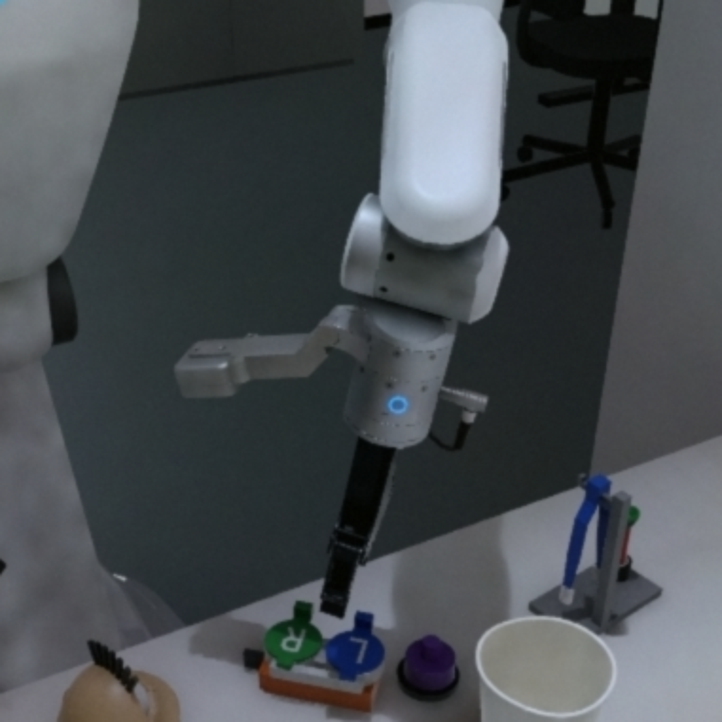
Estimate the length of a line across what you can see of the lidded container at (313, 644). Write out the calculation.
Actual size ≈ 9.2 cm
Opposite edges: (265, 636), (384, 656)
Apparent size = √((384 - 265)² + (656 - 636)²) = 121 px
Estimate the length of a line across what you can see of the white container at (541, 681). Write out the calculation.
Actual size ≈ 7.9 cm
Opposite edges: (481, 718), (602, 709)
Apparent size = √((602 - 481)² + (718 - 709)²) = 121 px
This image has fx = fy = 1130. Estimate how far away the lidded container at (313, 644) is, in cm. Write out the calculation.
Distance = focal length × actual size / apparent size = 1130 × 9.2 / 121 = 85.9 cm
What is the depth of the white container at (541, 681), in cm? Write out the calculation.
Distance = focal length × actual size / apparent size = 1130 × 7.9 / 121 = 73.8 cm
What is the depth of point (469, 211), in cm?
61.0
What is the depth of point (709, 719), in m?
0.830
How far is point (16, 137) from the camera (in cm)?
90.6
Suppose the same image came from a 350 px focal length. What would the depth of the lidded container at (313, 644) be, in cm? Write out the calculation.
Distance = focal length × actual size / apparent size = 350 × 9.2 / 121 = 26.6 cm
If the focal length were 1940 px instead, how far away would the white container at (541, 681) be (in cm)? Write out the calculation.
Distance = focal length × actual size / apparent size = 1940 × 7.9 / 121 = 126.7 cm
